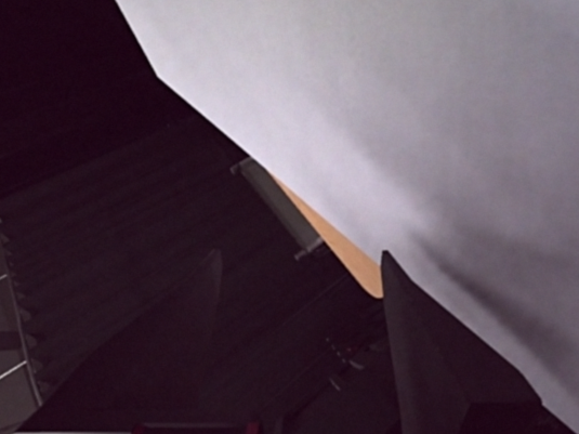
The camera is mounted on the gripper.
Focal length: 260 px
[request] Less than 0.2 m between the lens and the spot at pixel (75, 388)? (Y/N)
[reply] Y
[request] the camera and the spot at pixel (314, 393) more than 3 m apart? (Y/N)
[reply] N
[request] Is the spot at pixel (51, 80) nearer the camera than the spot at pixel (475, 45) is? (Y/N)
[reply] N
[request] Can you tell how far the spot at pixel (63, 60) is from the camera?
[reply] 1.41 m
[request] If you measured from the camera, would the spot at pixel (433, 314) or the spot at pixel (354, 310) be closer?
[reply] the spot at pixel (433, 314)
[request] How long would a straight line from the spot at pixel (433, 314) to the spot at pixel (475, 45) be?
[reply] 0.09 m
